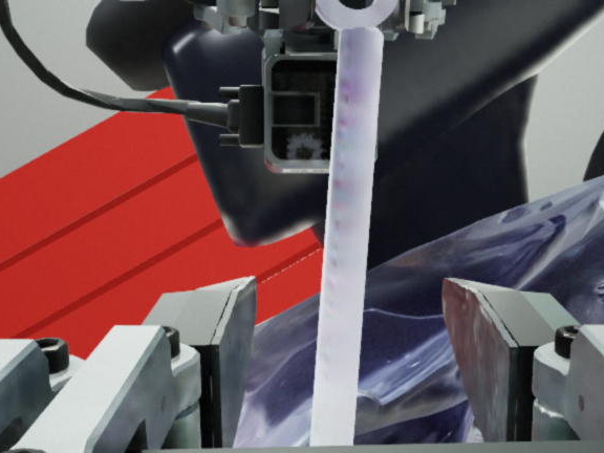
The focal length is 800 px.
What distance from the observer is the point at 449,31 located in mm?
711

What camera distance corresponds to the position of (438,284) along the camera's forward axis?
0.689 meters

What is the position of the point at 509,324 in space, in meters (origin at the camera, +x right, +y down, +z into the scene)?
(0.030, 0.014, 0.115)

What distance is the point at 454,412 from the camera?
657mm

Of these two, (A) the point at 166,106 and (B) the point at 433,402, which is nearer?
(A) the point at 166,106

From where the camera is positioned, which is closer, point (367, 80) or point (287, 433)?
point (367, 80)

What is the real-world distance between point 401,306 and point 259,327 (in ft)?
1.222

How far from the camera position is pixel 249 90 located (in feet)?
0.993

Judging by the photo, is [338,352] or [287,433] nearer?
[338,352]

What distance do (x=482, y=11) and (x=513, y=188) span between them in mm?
201

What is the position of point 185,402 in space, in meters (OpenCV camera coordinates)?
(-0.014, 0.021, 0.098)

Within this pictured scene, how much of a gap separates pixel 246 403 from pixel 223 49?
13.66 inches

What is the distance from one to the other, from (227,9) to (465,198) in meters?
0.611

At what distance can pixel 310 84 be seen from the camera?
0.965 ft

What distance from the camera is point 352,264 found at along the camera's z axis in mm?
168

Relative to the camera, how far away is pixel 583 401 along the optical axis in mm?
87

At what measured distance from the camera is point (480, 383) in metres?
0.126
